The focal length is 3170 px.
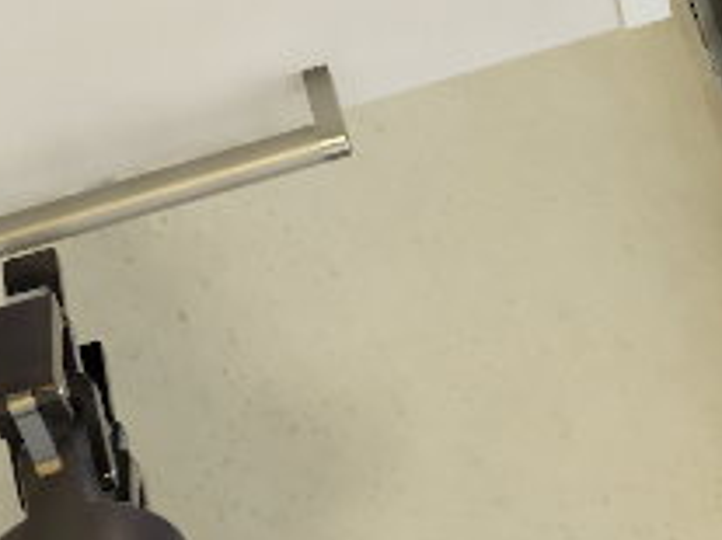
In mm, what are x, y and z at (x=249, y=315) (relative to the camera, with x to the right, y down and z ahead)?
(-63, 26, 1782)

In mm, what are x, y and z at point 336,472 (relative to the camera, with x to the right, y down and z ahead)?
(-14, 111, 1742)

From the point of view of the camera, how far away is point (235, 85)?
122.2 cm

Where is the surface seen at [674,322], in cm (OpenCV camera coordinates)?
(17.0, 2.8, 173.8)

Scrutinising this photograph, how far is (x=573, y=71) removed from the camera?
179.9 cm

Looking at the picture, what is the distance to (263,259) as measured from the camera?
5.880 feet

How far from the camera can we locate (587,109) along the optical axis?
1790 mm

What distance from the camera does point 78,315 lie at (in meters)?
1.800

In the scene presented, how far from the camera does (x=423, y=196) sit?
1.789 m

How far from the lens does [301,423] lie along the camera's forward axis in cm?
175.5

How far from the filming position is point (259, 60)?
1207mm

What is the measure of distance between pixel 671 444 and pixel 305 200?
25.2 cm

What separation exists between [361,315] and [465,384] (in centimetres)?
7.3

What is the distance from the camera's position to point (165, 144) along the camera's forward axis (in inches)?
49.44

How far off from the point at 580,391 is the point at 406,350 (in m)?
0.100
